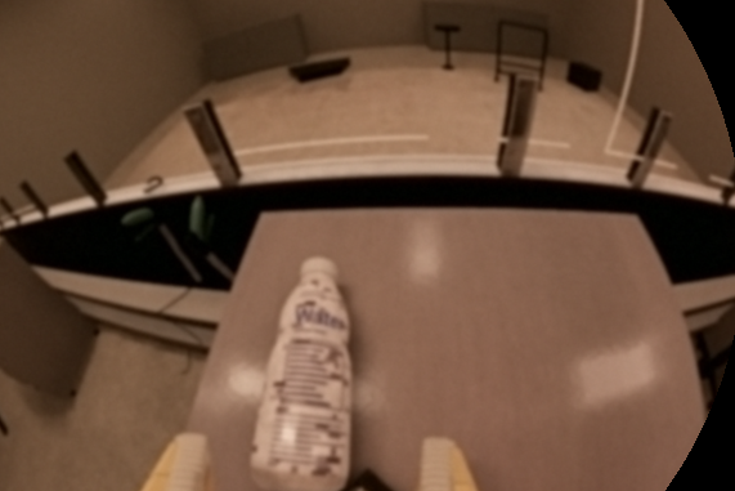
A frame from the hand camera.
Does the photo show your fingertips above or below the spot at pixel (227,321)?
In the photo, the fingertips are below the spot at pixel (227,321).
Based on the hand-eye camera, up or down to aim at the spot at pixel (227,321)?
For the jaws to point directly at the spot at pixel (227,321), the camera frame direction is up.
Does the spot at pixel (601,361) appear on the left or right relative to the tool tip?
With the gripper as reference, the spot at pixel (601,361) sits to the right.
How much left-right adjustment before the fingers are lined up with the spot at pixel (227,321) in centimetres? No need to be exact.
The off-center distance of the spot at pixel (227,321) from the gripper centerline is 10 cm left.
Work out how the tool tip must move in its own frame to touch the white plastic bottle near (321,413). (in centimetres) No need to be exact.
The arm brings its fingertips to the white plastic bottle near (321,413) by translating the gripper 0 cm right, 0 cm up and 4 cm forward.
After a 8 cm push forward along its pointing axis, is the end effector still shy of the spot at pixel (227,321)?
Yes.
